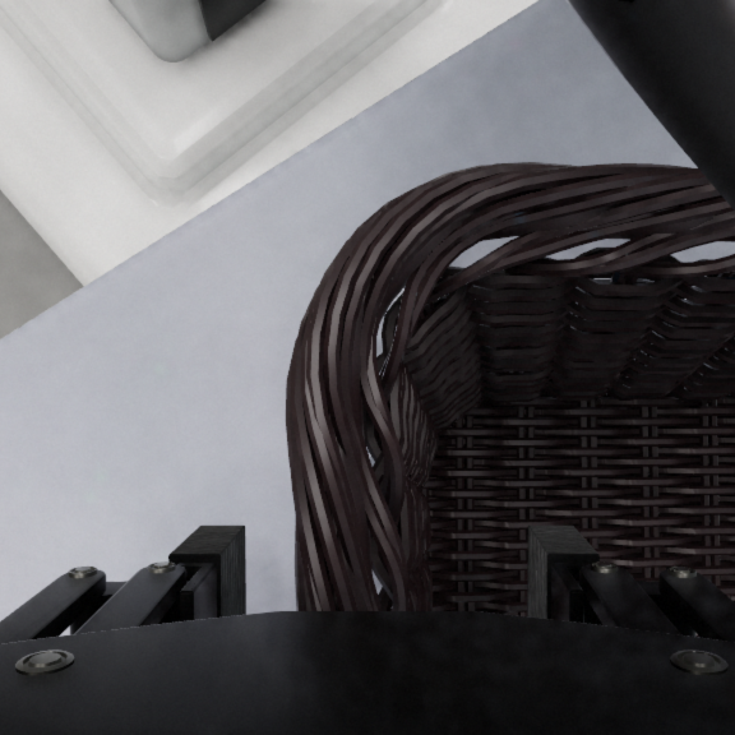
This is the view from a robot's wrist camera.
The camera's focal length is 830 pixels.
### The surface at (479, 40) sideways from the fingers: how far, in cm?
2.6 centimetres to the right

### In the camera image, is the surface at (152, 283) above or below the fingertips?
above

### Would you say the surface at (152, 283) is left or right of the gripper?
left

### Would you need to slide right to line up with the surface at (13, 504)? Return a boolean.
false

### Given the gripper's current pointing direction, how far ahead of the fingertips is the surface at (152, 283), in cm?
9.5 centimetres

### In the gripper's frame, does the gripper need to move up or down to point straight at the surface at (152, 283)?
up

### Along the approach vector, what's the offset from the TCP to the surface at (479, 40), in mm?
113 millimetres

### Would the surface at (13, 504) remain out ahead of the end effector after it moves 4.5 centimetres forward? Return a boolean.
true

